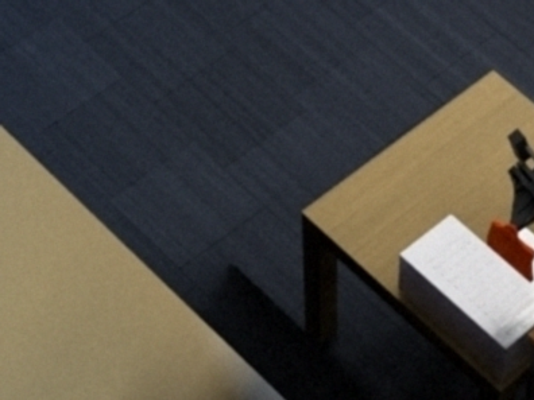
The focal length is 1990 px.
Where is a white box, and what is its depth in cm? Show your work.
Location: (487, 283)
Edges: (443, 329), (505, 261)
Size in the image = sqrt((505 - 443)**2 + (329 - 261)**2) = 92 px
Physical size ~ 17.7 cm
Depth = focal length * physical size / size in the image = 1990 * 17.7 / 92 = 382.9 cm
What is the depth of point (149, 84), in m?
4.64
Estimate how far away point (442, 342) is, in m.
3.78
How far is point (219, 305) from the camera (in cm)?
431.8
